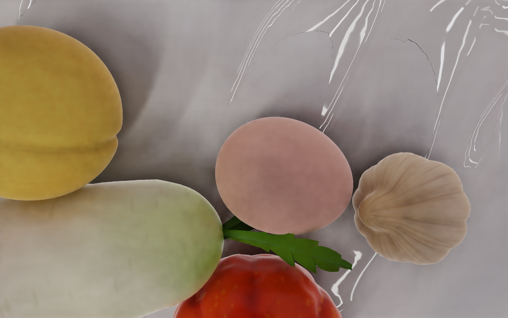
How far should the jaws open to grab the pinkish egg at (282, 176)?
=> 5.2 cm.
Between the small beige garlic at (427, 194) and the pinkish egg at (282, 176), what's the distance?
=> 5.6 cm.
